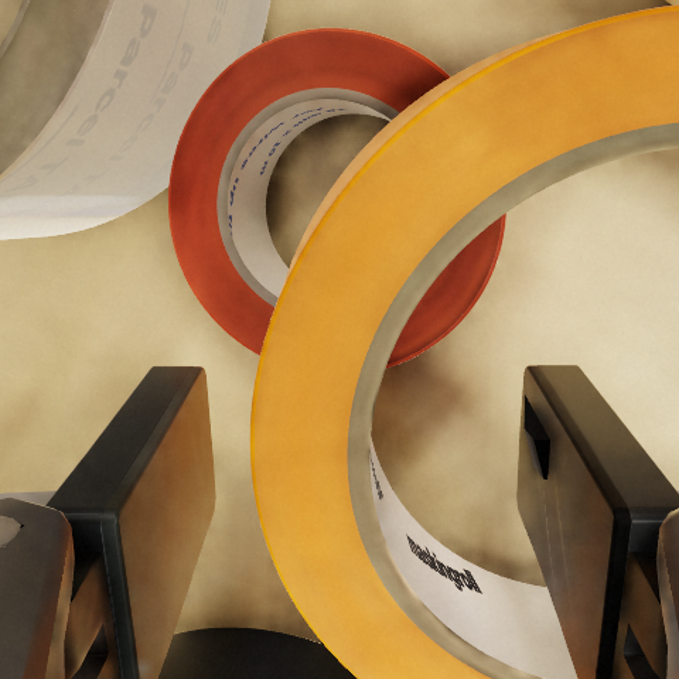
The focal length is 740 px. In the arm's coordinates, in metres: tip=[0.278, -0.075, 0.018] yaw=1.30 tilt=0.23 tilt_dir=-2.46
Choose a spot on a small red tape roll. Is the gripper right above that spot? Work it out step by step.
Small red tape roll: at (211, 193)
Spot straight below the gripper: (367, 420)
Offset right in the picture ≈ -0.026 m
Offset up in the picture ≈ 0.033 m
Picture right, in the arm's axes = (cos(yaw), sin(yaw)) = (cos(1.30), sin(1.30)) = (0.267, 0.964)
Picture up, in the arm's axes = (-sin(yaw), cos(yaw)) = (-0.964, 0.267)
Move = offset right * picture right + offset up * picture up = -0.026 * (0.267, 0.964) + 0.033 * (-0.964, 0.267) = (-0.039, -0.016) m
Target = tip + move = (0.278, -0.075) + (-0.039, -0.016) = (0.239, -0.091) m
Distance to move = sqrt((-0.039)^2 + (-0.016)^2) = 0.042 m
Lined up (within 0.02 m)? 0.042 >= 0.02, so no
